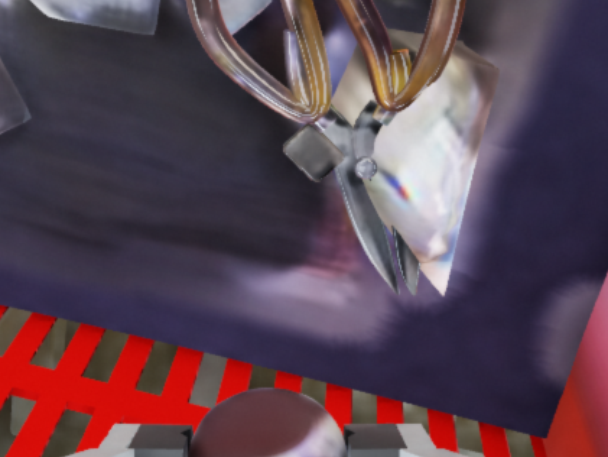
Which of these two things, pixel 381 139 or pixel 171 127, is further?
pixel 171 127

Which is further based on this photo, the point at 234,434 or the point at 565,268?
the point at 565,268

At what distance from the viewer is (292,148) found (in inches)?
13.59

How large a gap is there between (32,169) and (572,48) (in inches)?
10.47

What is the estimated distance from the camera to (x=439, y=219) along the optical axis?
34.6 cm

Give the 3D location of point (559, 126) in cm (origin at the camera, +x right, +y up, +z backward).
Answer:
(11.4, 4.5, -35.9)

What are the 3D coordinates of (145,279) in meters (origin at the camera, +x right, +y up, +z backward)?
(-0.087, -0.028, -0.434)

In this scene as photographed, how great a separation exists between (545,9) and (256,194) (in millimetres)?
157

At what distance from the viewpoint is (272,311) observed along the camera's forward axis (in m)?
0.432

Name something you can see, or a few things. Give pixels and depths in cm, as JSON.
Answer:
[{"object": "bronze handled scissors", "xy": [335, 149], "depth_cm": 34.5}]

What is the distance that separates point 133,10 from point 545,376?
0.276 m

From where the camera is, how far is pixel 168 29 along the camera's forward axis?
368 mm

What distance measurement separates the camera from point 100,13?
1.102 ft

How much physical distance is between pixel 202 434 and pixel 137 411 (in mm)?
288

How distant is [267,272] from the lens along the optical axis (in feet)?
1.378

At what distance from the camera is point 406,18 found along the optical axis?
0.345 metres

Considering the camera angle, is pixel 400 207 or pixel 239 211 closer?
pixel 400 207

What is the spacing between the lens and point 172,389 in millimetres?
430
